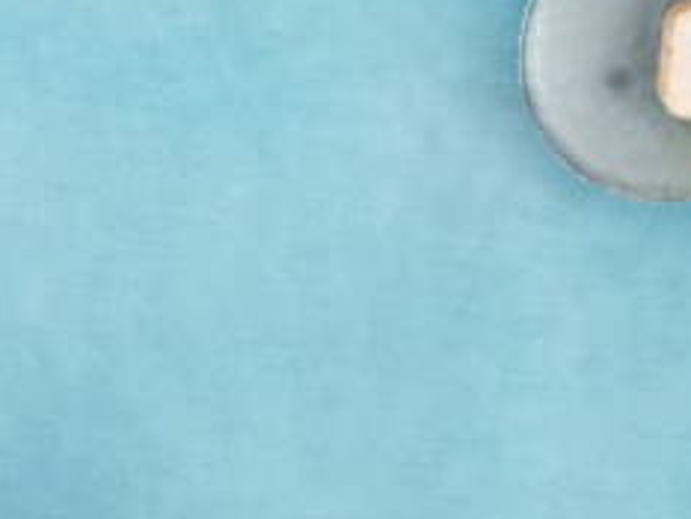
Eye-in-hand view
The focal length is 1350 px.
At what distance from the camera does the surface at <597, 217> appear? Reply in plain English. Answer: Around 0.290 m.
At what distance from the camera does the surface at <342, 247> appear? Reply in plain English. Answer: Around 0.293 m.
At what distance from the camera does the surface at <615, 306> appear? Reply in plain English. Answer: Around 0.299 m.
